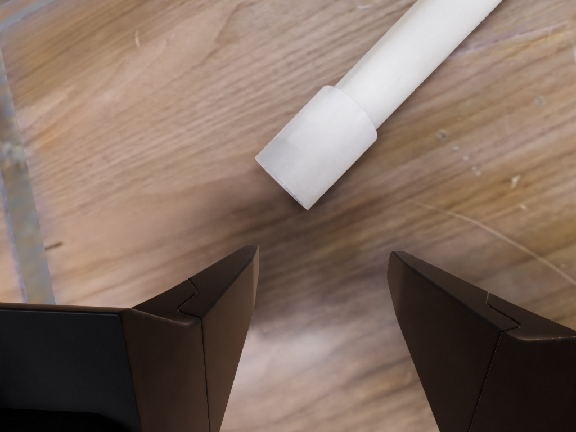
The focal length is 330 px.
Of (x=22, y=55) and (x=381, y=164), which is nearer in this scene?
(x=381, y=164)

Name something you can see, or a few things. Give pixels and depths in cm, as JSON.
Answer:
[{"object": "white tube", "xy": [333, 125], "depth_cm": 13.3}]

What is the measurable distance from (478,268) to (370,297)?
0.162ft

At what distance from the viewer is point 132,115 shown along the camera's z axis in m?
0.188

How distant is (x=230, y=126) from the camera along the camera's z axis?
0.579ft

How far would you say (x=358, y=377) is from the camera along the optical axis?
149 millimetres

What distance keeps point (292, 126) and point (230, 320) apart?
8.9cm

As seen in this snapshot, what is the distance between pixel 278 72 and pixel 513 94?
0.378 feet

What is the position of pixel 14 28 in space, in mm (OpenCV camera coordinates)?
(-174, -119, 211)

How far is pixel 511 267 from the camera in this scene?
14.5 centimetres

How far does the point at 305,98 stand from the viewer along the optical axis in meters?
0.172

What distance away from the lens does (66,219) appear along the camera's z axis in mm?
185

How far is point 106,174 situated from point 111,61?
0.227ft

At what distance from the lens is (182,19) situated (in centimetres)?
19.1

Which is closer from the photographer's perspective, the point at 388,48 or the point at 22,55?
the point at 388,48

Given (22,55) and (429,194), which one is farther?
(22,55)

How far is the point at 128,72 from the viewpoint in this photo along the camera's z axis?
192mm

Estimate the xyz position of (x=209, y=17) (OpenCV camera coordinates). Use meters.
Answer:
(-0.045, -0.113, 0.188)
